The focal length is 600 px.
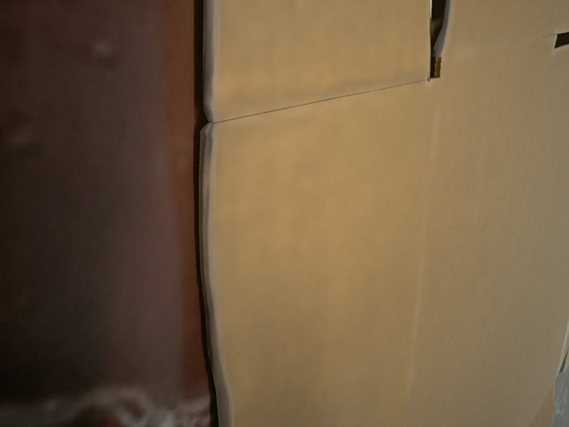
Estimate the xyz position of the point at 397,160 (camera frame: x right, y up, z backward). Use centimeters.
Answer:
(1.8, 0.8, -9.5)

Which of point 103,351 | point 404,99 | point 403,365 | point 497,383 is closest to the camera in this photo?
point 103,351

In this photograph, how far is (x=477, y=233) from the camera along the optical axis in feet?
0.422

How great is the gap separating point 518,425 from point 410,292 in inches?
5.39

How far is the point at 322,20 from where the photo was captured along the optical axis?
0.074 m

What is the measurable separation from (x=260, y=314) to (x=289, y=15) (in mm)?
39

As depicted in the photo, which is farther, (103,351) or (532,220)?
(532,220)

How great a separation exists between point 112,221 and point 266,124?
0.021 m

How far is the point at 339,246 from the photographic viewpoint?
0.298 ft

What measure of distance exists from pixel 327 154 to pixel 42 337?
0.138 feet

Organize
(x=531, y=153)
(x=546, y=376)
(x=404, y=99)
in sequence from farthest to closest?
(x=546, y=376) > (x=531, y=153) > (x=404, y=99)

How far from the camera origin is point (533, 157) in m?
0.148

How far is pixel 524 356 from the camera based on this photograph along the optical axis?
7.66 inches

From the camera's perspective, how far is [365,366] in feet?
0.339

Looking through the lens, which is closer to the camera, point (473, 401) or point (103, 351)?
point (103, 351)

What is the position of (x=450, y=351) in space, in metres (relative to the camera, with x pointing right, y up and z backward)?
(0.037, -0.031, -0.133)

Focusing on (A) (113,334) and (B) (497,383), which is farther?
(B) (497,383)

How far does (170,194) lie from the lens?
6.8cm

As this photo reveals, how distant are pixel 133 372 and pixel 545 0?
0.366ft

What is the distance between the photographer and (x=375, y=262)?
0.325 ft

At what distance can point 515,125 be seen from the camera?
13.1 cm

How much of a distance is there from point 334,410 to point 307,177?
0.043 meters

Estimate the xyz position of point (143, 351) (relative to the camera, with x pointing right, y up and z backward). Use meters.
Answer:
(-0.017, -0.016, -0.070)
